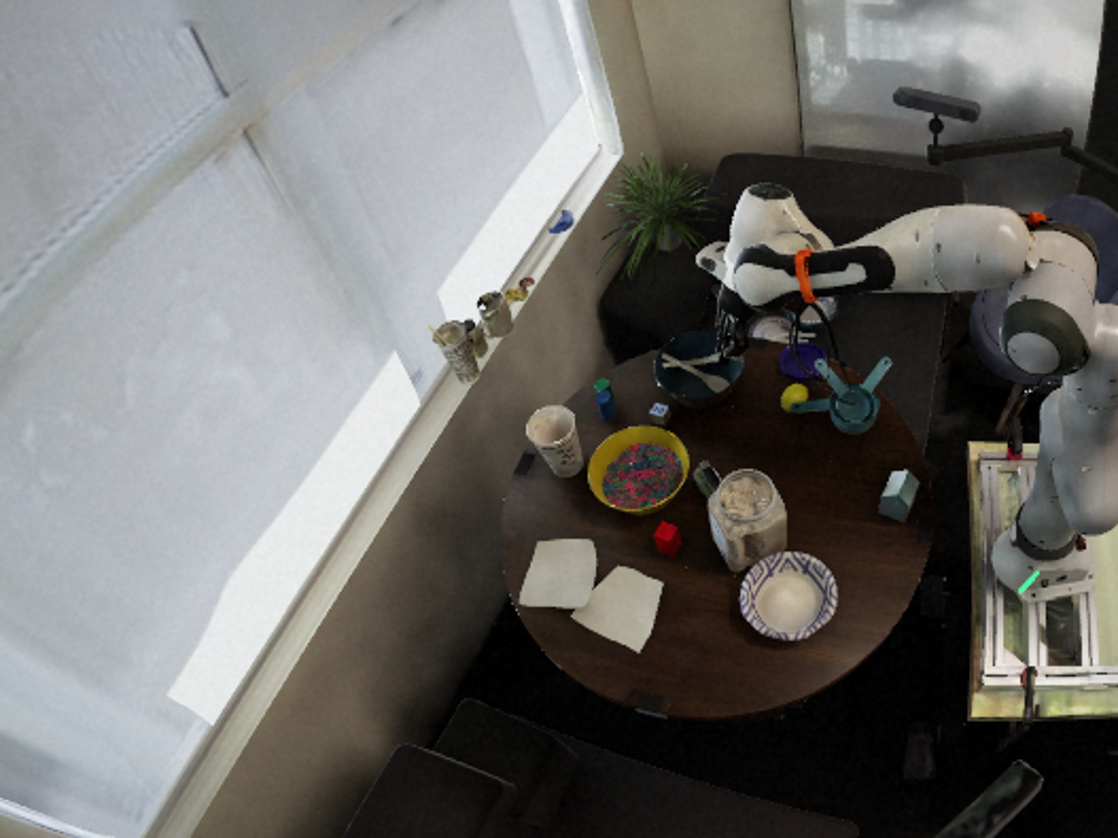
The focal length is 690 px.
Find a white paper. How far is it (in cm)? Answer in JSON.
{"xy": [556, 571], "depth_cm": 112.6}
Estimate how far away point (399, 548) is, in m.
1.613
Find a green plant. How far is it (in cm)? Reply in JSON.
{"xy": [665, 200], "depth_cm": 220.3}
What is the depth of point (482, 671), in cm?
203.2
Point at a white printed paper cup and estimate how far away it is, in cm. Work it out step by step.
Location: (561, 455)
Edge pixels: (546, 407), (561, 477)
Size in the image = √((561 - 546)² + (477 - 407)²) = 72 px
True size ≈ 13.2 cm
Distance from the camera = focal length · true size / size in the image = 690 · 13.2 / 72 = 126.5 cm
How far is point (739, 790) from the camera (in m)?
1.613
